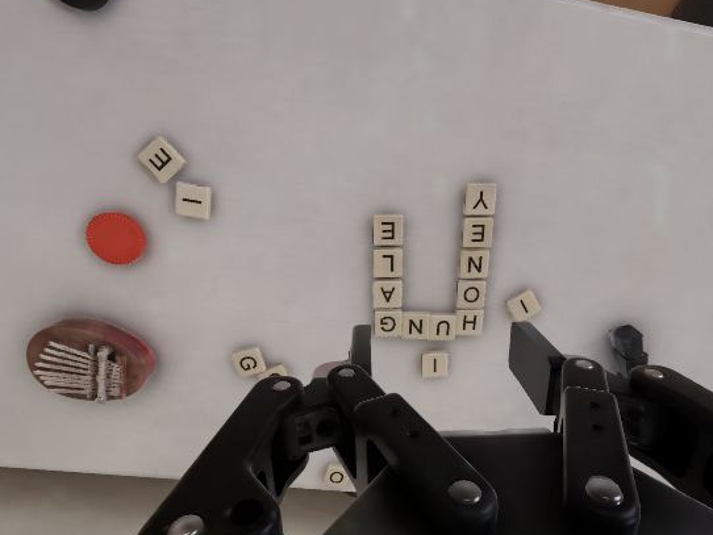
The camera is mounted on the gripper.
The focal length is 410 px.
point column 44, row 421 farther than point column 572, row 72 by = 7.0 cm
point column 26, row 483 farther than point column 621, row 125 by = 11.2 cm
point column 512, row 235 farther than point column 186, row 518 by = 19.4 cm
which farther point column 288, row 533 vs the brown kalimba at column 75, row 356 = Point column 288, row 533
the red disc at column 120, row 232 z-depth = 26.4 cm
